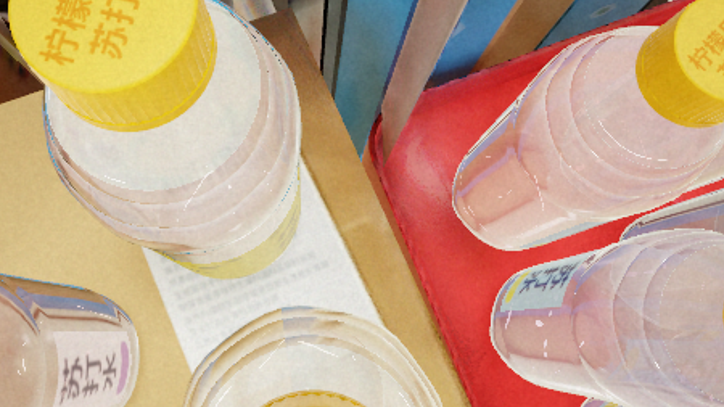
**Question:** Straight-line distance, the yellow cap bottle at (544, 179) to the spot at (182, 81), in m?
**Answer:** My estimate is 0.158 m.

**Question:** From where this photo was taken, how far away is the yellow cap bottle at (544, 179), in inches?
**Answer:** 9.3 in.

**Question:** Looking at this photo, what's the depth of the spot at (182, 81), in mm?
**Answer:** Depth: 109 mm.

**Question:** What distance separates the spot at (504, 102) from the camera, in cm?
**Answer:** 37.9 cm, roughly.

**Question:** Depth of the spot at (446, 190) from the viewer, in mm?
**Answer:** Close to 367 mm.

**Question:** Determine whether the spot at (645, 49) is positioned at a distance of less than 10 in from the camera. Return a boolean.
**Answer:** True

